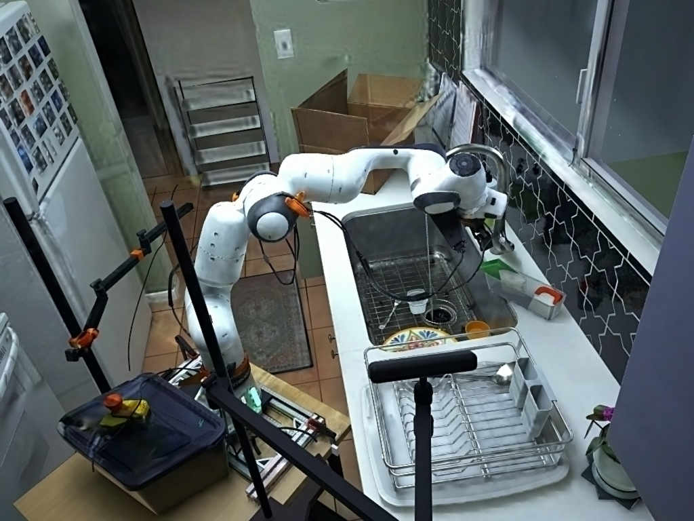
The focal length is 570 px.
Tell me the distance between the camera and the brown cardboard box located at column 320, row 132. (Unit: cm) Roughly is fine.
~209 cm
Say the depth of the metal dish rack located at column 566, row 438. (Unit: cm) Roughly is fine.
~113 cm
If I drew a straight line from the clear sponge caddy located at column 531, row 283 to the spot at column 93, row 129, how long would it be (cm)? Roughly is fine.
~206 cm
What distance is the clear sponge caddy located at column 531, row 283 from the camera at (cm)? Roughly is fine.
~160 cm
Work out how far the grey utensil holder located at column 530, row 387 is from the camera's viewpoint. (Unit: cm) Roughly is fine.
~120 cm
